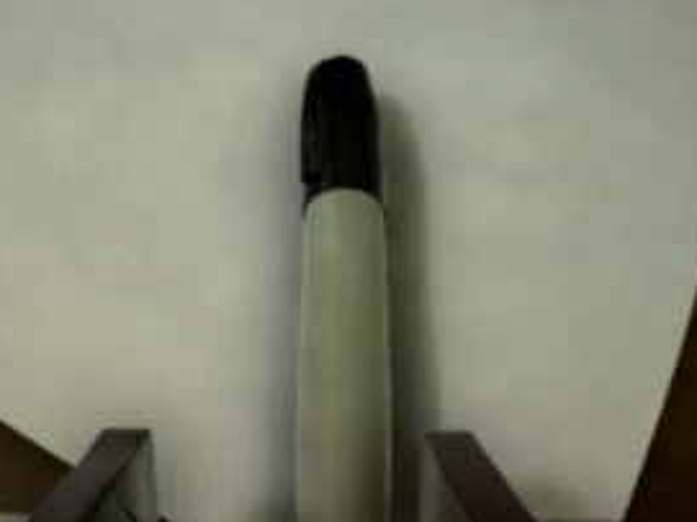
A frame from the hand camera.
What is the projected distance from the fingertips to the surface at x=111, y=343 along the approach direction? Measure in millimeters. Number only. 37
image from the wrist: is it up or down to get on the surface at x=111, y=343 up
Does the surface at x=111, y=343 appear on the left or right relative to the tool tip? left
